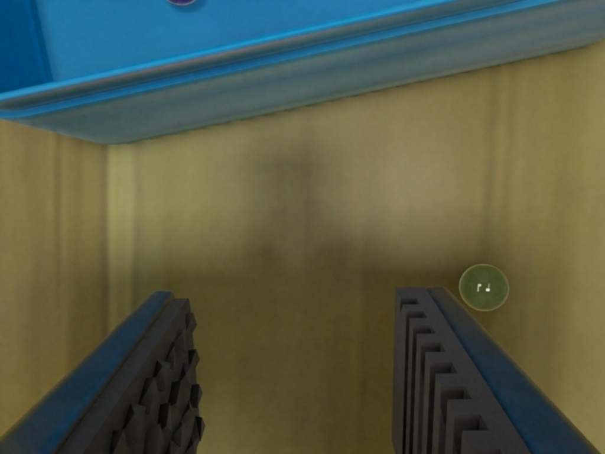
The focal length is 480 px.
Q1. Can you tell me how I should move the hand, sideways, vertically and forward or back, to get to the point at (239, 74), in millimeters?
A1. left by 14 millimetres; up by 43 millimetres; forward by 47 millimetres

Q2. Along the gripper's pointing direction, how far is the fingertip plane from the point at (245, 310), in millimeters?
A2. around 85 millimetres

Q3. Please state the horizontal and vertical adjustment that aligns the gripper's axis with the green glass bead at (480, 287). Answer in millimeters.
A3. right by 51 millimetres; down by 15 millimetres

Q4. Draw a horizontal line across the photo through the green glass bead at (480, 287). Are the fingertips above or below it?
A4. below

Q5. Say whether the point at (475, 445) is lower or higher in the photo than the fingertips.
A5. lower

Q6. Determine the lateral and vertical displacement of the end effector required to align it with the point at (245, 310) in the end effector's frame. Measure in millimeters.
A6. left by 20 millimetres; down by 29 millimetres

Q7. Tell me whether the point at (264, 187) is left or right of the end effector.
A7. left

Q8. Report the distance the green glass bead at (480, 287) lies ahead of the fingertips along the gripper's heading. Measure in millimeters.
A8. around 73 millimetres

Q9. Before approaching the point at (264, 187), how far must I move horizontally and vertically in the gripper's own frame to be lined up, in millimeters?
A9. left by 14 millimetres; up by 12 millimetres

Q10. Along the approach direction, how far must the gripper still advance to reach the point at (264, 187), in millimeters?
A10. around 92 millimetres

